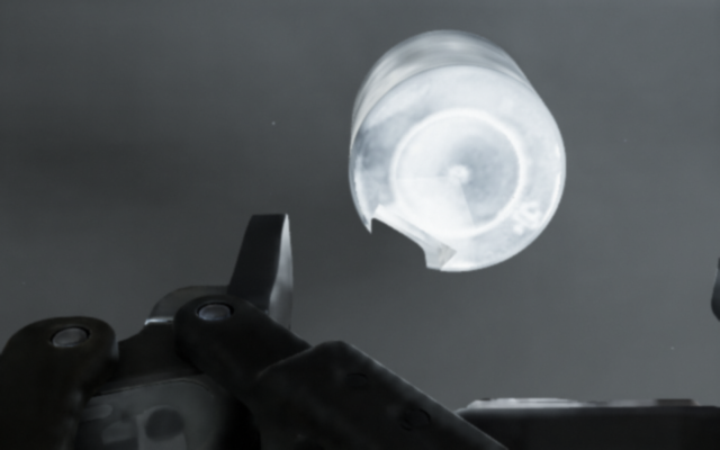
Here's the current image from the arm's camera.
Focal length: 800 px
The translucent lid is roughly 0.06 meters across.
